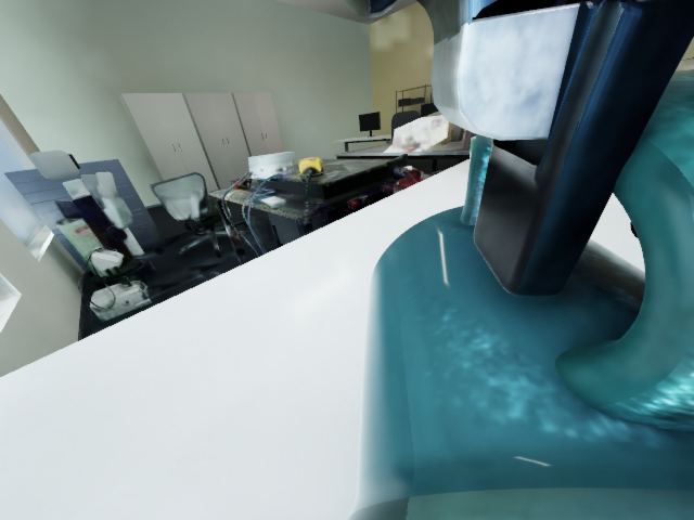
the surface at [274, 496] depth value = 13.3 cm
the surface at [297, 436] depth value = 15.9 cm
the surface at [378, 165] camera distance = 107.4 cm
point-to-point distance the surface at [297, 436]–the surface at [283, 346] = 8.3 cm
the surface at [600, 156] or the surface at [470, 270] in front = The surface at [600, 156]
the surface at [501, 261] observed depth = 4.2 cm
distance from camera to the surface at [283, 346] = 22.7 cm
